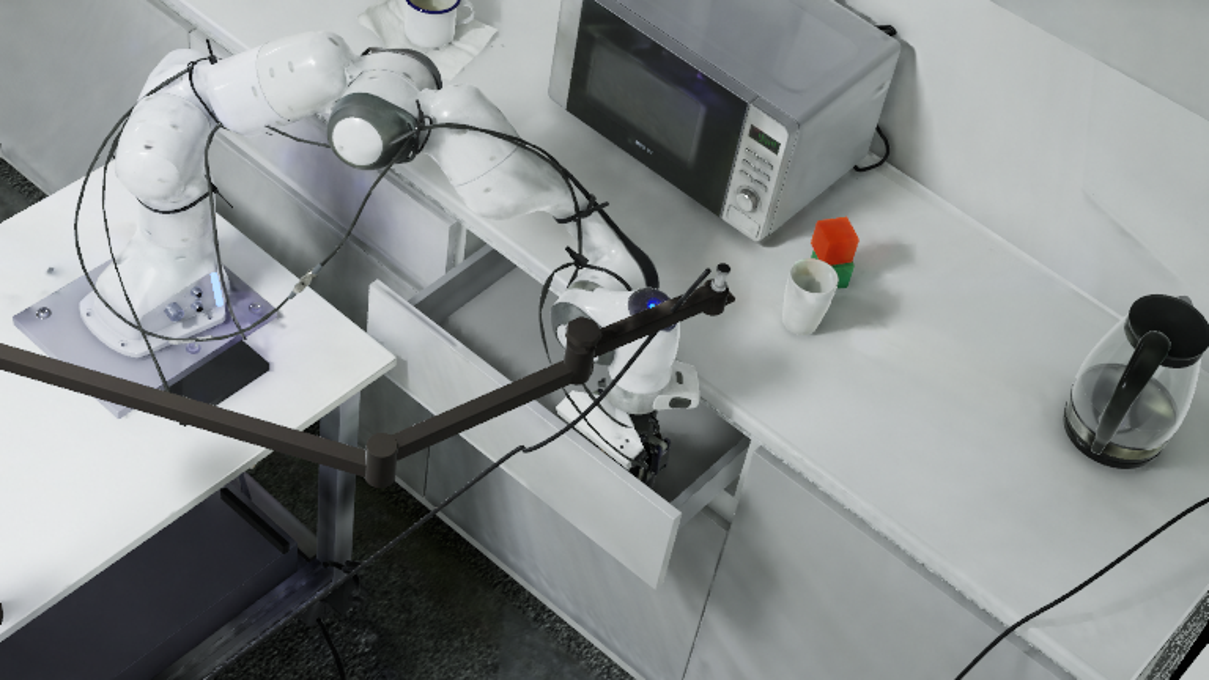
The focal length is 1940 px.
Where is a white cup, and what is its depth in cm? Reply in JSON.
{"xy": [439, 16], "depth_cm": 310.4}
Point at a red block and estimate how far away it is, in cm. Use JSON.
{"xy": [836, 233], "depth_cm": 285.5}
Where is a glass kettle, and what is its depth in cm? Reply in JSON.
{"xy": [1135, 411], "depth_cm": 266.2}
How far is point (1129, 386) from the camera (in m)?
2.575
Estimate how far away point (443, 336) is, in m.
2.845
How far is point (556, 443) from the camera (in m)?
2.778
